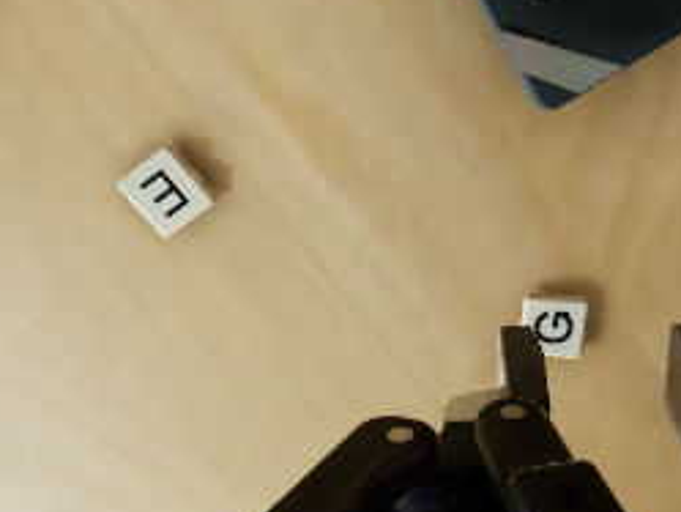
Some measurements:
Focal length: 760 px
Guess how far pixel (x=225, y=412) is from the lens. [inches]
10 inches
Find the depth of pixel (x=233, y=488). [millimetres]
254 millimetres
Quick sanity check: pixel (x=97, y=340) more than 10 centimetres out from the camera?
yes
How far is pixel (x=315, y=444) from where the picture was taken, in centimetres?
24 centimetres
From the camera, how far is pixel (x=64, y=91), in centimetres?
22 centimetres
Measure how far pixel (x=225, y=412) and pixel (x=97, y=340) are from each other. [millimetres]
42 millimetres
